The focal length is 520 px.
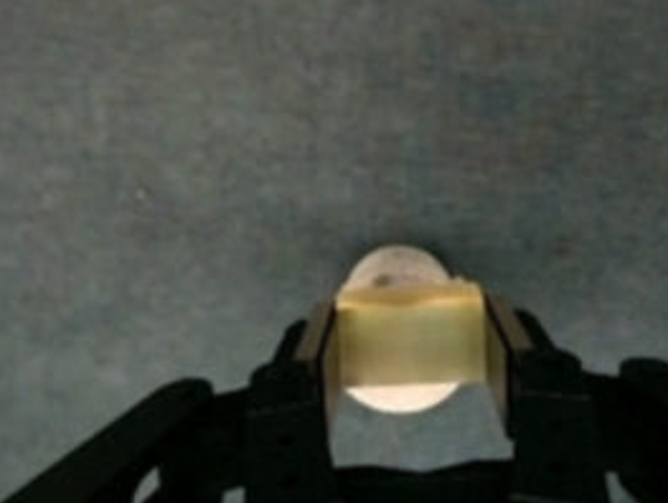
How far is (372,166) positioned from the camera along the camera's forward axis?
0.720 ft

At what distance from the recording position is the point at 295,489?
75 millimetres

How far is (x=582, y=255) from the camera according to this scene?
0.218 meters

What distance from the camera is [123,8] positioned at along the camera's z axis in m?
0.216

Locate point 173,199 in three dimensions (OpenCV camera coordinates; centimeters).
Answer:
(-6.5, -2.7, 23.5)

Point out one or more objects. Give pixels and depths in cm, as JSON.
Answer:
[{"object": "small block", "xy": [412, 339], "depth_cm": 14.6}]

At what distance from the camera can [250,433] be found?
3.45 inches

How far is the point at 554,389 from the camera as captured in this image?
0.097 meters

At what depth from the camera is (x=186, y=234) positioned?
0.783 feet

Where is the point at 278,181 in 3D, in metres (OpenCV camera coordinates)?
(-0.021, -0.034, 0.227)

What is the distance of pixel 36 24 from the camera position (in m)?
0.222
